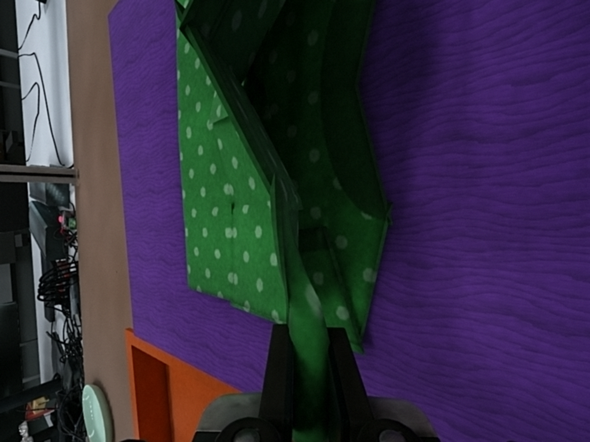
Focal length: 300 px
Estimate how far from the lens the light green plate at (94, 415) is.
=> around 0.853 metres
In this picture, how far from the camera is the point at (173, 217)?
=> around 0.317 metres
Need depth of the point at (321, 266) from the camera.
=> around 0.184 metres
